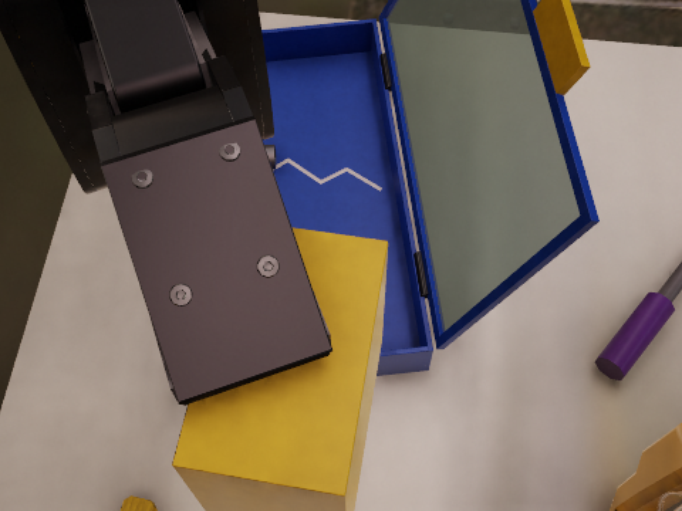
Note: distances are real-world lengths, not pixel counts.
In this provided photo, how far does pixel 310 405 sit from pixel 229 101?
2.05 inches

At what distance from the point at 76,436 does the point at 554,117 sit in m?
0.317

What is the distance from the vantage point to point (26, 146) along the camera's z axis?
133.5cm

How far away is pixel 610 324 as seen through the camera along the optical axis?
527 millimetres

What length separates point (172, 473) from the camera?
0.488 metres

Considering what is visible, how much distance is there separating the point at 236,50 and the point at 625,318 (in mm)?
392

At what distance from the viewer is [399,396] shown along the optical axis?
0.508m

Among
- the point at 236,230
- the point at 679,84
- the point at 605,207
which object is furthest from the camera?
the point at 679,84

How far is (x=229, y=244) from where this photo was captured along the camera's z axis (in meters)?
0.140

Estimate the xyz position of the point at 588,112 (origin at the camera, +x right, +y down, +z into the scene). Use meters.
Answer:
(0.170, -0.098, 0.599)

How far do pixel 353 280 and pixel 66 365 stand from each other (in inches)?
16.02

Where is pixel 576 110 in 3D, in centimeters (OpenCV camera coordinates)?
(16.1, -10.0, 60.0)

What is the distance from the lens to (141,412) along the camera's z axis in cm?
50.5

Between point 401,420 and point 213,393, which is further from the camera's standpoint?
point 401,420

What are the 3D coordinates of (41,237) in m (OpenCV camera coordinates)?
(-0.436, -0.026, 1.261)

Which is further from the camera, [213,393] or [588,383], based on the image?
[588,383]

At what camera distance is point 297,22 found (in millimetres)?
640

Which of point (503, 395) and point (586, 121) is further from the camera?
point (586, 121)

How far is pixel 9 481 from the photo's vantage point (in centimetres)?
48.7

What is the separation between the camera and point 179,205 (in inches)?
5.47

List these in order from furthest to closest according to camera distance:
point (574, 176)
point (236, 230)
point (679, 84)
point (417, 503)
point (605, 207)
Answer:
point (679, 84) > point (605, 207) > point (417, 503) > point (574, 176) > point (236, 230)

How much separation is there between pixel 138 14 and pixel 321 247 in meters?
0.053

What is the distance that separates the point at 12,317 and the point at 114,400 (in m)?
0.769
